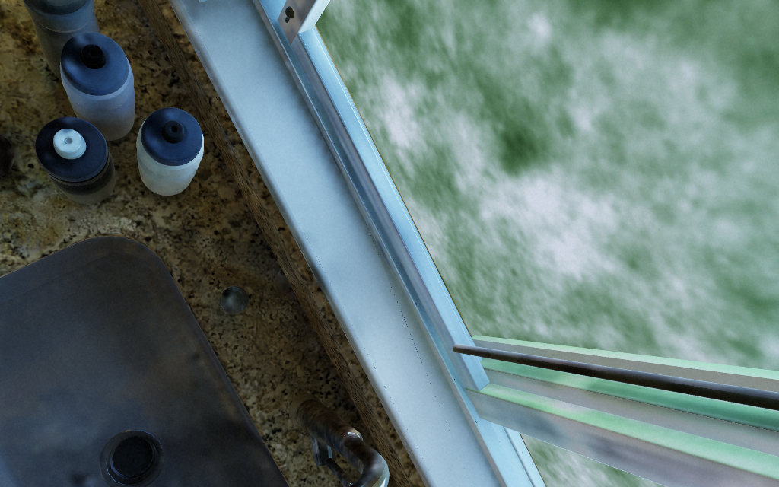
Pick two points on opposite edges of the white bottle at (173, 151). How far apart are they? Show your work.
True span ~ 7.6 cm
Opposite edges: (136, 151), (203, 151)
Span in the image = 203 - 136 = 67 px
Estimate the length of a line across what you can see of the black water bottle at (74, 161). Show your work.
True span ~ 7.2 cm
Opposite edges: (47, 175), (107, 145)
Span in the image = sqrt((107 - 47)**2 + (175 - 145)**2) = 67 px
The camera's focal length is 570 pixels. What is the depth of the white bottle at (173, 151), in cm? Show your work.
Depth = focal length * true span / span in the image = 570 * 7.6 / 67 = 64.7 cm
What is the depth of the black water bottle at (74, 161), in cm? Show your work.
Depth = focal length * true span / span in the image = 570 * 7.2 / 67 = 61.3 cm
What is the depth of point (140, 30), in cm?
84.5
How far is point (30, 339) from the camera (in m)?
0.969
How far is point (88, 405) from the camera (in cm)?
99.3
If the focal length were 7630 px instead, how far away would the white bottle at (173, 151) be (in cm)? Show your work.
Depth = focal length * true span / span in the image = 7630 * 7.6 / 67 = 865.5 cm
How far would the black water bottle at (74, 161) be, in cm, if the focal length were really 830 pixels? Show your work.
Depth = focal length * true span / span in the image = 830 * 7.2 / 67 = 89.2 cm
